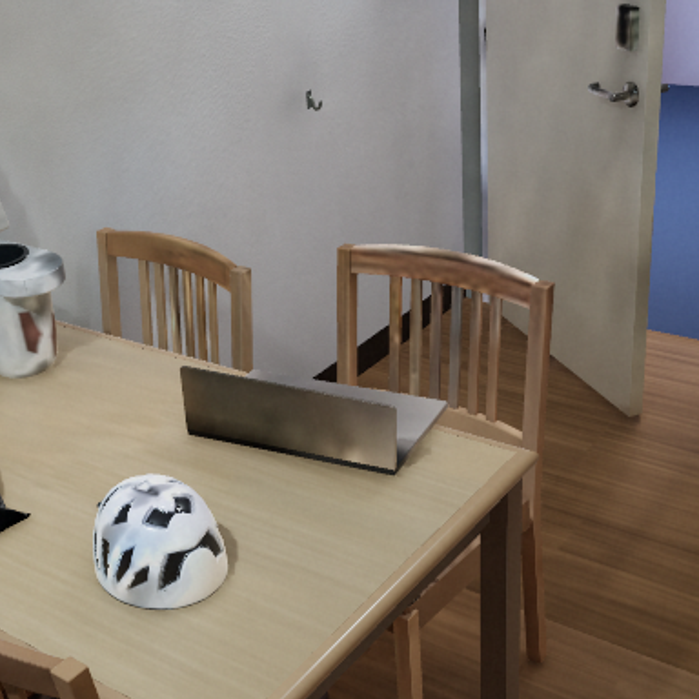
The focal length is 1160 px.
Looking at the picture, what's the actual width of the white helmet in feet? Number only. -> 0.6
Quick one: the white helmet or the wooden chair at (71, 696), which is farther out from the camera? -> white helmet
